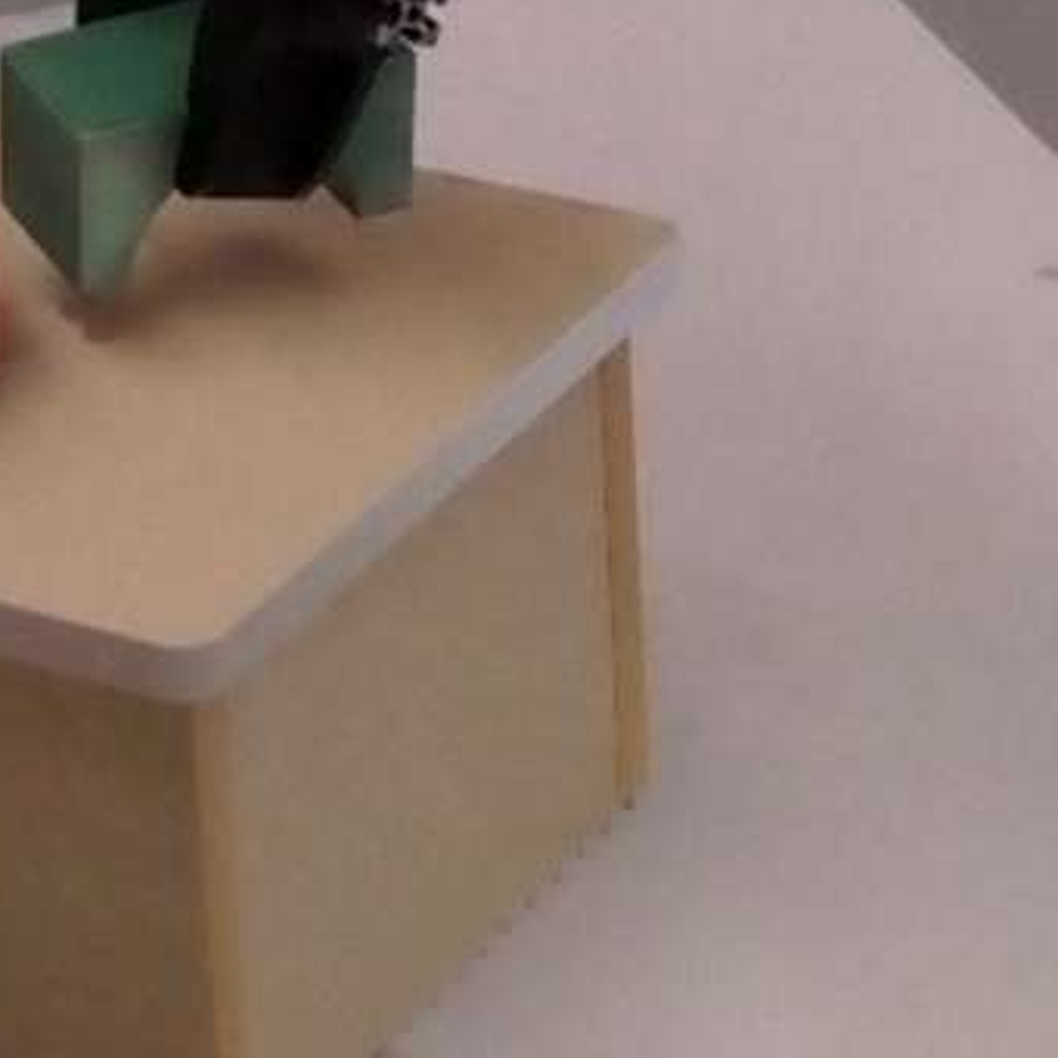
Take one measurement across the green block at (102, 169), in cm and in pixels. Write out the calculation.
Actual span ~ 4.2 cm
Edge pixels: (102, 21), (102, 287)
Span in pixels = 287 - 21 = 266 px
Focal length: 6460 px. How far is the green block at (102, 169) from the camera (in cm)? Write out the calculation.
Distance from the camera = focal length * actual span / span in pixels = 6460 * 4.2 / 266 = 102.0 cm
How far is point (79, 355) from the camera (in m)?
1.008
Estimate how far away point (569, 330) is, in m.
1.005
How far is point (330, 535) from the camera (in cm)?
94.9
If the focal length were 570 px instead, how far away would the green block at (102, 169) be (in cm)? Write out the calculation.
Distance from the camera = focal length * actual span / span in pixels = 570 * 4.2 / 266 = 9.0 cm
